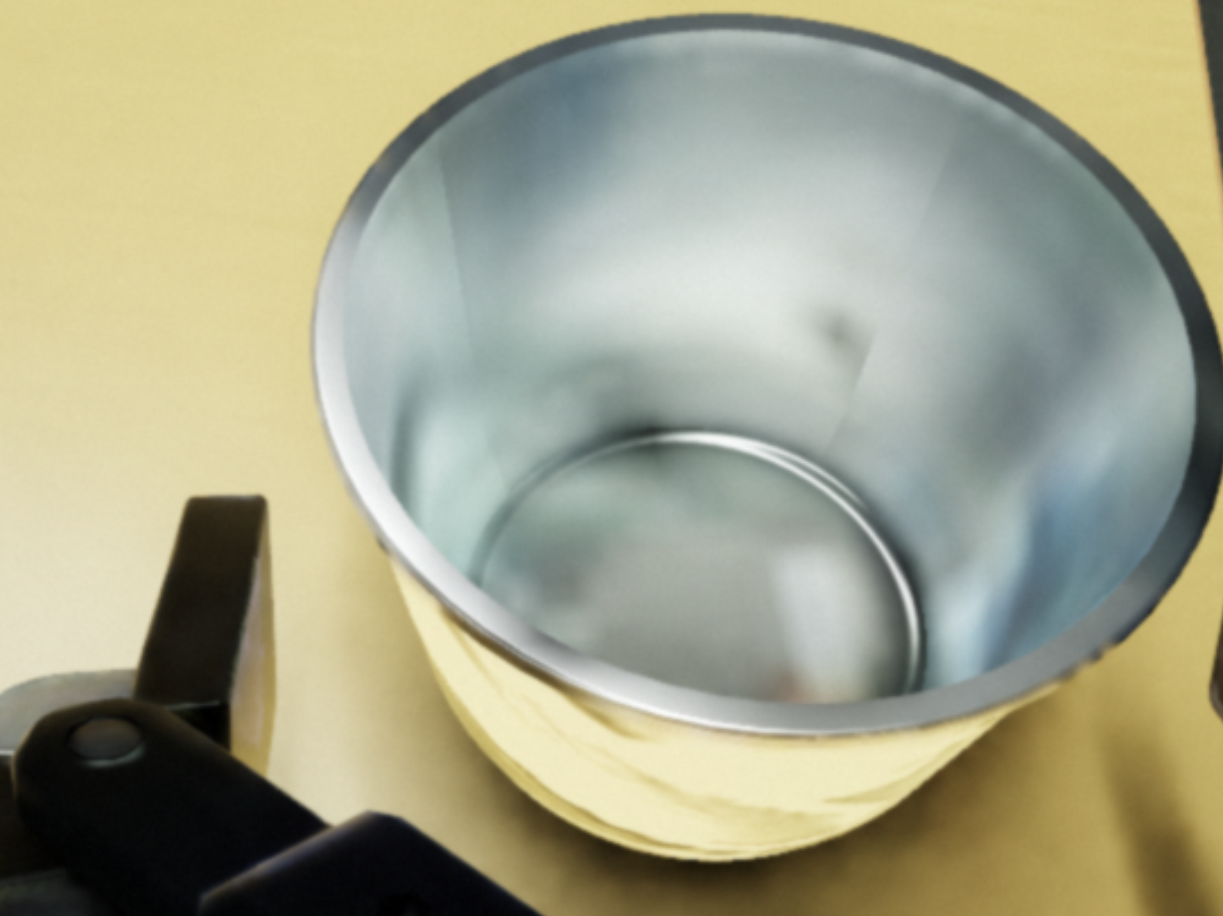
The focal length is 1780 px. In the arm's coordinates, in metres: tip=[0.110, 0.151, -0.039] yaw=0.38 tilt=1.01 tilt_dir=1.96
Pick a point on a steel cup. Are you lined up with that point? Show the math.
Steel cup: pixel (835, 482)
Spot straight below the gripper: (690, 670)
Offset right in the picture ≈ 0.019 m
Offset up in the picture ≈ 0.025 m
Picture right, in the arm's axes = (cos(yaw), sin(yaw)) = (cos(0.38), sin(0.38)) = (0.929, 0.371)
Picture up, in the arm's axes = (-sin(yaw), cos(yaw)) = (-0.371, 0.929)
Move = offset right × picture right + offset up × picture up = 0.019 × (0.929, 0.371) + 0.025 × (-0.371, 0.929) = (0.008, 0.030) m
Target = tip + move = (0.110, 0.151) + (0.008, 0.030) = (0.118, 0.181) m
Distance to move = √(0.008² + 0.030²) = 0.031 m
Lined up (within 0.02 m)? 0.031 ≥ 0.02, so no
